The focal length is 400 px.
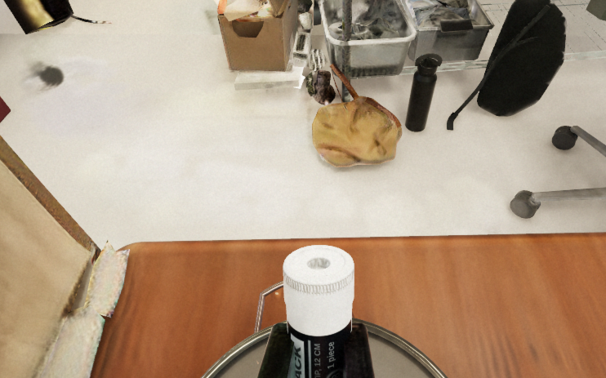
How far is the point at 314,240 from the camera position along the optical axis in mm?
237

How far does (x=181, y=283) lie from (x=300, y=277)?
14.7 cm

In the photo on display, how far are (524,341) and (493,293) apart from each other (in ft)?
0.086

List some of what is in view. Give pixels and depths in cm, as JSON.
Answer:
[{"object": "black flask", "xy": [420, 111], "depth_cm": 134.1}, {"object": "yellow-brown pouch", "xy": [344, 146], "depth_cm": 126.4}, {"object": "black backpack", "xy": [537, 24], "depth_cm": 112.4}]

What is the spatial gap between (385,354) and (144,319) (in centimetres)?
13.0

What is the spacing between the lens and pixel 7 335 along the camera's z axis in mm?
184

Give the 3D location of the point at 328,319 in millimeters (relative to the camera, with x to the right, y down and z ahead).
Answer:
(7, 32, 98)

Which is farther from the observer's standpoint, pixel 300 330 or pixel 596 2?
pixel 596 2

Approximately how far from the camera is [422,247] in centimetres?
22.7

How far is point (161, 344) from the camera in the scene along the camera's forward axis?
20.4 cm

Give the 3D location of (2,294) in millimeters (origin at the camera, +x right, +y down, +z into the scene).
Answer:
(-126, 44, 181)

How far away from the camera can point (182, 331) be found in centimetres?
20.8

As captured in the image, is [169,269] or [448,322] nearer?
[448,322]

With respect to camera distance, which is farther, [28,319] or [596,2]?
[596,2]

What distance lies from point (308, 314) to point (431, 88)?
1.301 m

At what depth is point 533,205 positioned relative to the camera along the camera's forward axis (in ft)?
3.638

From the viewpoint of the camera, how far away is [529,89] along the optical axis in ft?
4.313

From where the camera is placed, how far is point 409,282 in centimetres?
21.5
